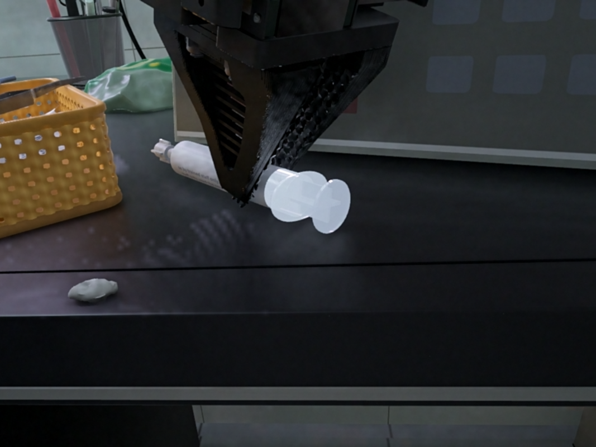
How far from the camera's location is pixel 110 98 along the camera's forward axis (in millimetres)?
415

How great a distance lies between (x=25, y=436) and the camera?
0.415 m

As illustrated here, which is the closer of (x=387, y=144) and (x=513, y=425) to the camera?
(x=387, y=144)

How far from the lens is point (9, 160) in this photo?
193 mm

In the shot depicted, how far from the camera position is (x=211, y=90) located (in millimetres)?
188

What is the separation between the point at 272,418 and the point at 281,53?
3.328 ft

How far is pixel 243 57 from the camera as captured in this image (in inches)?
5.33

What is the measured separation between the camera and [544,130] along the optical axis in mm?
221

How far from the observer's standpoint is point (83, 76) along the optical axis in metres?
0.275

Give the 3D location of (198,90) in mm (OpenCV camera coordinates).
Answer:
(-39, -52, 184)

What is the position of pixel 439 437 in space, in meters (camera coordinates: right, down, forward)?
(0.293, 0.441, 0.995)

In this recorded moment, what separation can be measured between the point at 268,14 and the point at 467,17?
13.3 centimetres

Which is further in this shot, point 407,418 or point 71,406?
point 407,418

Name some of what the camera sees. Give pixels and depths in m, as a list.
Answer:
- yellow basket (45, 180): 0.204 m
- white syringe (325, 206): 0.182 m

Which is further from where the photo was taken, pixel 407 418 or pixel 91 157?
pixel 407 418

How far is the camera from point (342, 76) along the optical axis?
6.84 inches

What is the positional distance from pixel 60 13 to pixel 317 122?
662mm

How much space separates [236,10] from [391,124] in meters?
0.141
